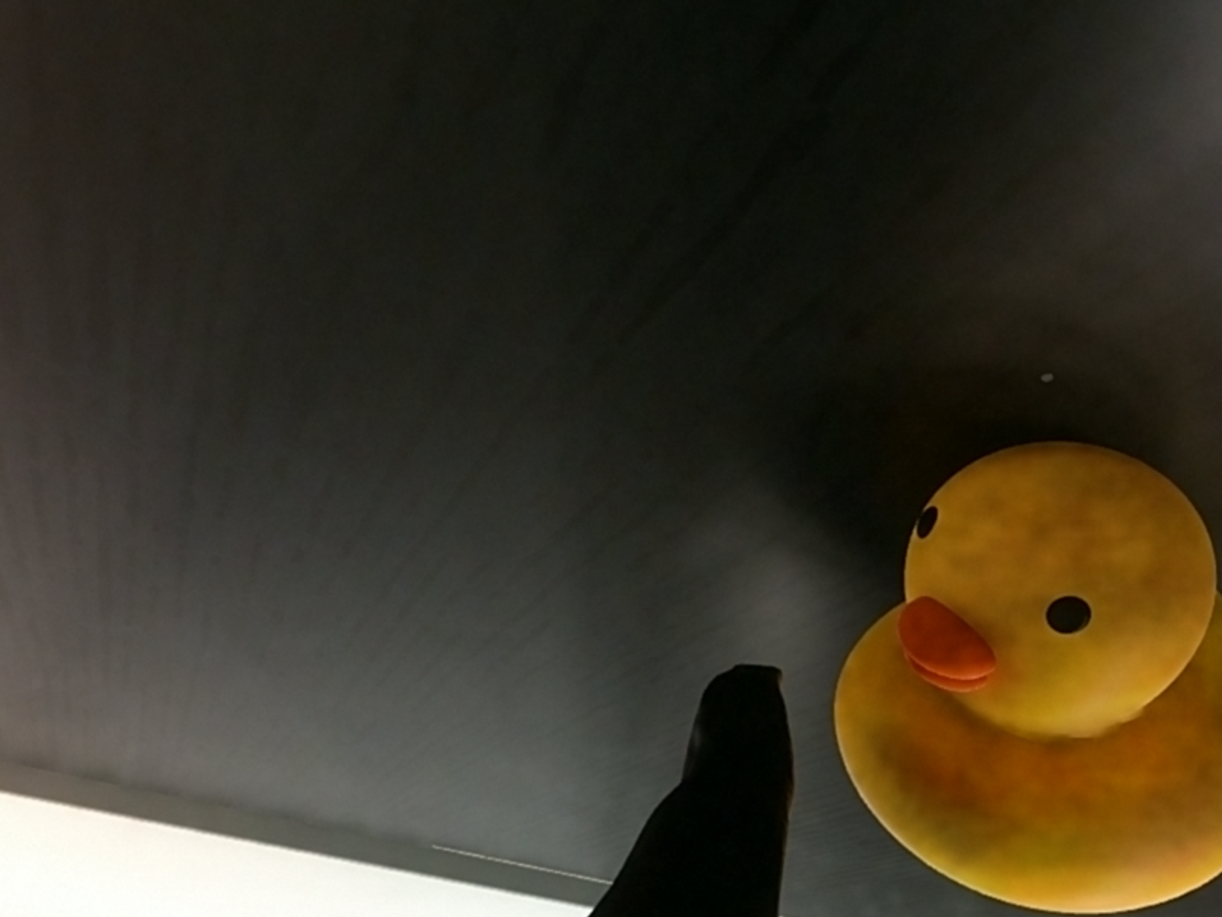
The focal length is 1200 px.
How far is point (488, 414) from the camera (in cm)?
12.7
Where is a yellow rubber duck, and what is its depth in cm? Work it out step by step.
Location: (1066, 759)
Edge pixels: (977, 891), (1179, 491)
Size in the image = sqrt((1179 - 977)^2 + (891 - 491)^2) = 448 px
Actual size: about 4.2 cm
Distance = focal length * actual size / size in the image = 1200 * 4.2 / 448 = 11.2 cm
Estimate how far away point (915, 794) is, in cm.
11.7
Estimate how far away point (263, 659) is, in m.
0.220
